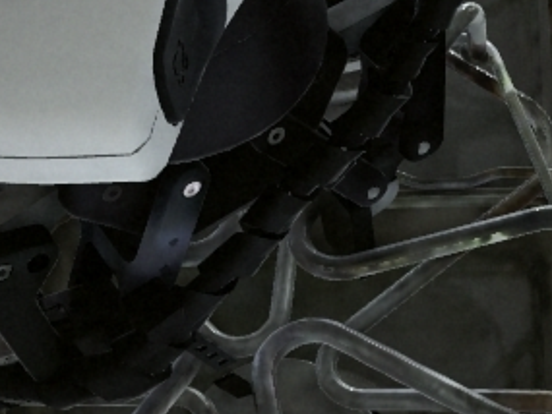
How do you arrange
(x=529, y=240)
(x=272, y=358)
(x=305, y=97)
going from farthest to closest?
(x=529, y=240) → (x=272, y=358) → (x=305, y=97)

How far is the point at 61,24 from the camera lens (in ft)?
0.703

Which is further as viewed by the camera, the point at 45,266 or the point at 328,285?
the point at 328,285

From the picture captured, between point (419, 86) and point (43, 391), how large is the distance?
13.0cm

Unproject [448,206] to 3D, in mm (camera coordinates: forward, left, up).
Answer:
(531, -69, 0)

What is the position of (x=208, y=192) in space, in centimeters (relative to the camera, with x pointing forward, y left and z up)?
(34.4, 1.7, 0.4)

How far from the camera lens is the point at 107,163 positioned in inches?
8.47

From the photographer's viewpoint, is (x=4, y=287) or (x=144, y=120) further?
(x=4, y=287)

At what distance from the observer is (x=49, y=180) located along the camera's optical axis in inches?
8.72

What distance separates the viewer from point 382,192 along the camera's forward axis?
38.7cm

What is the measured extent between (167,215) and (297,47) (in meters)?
0.063

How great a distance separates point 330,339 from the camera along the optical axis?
387 millimetres

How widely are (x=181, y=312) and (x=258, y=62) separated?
8.0 cm

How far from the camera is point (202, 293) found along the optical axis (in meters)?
0.338

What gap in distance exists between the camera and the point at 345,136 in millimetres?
333

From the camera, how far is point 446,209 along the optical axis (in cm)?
53.8

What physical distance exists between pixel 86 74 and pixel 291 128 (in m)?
0.132
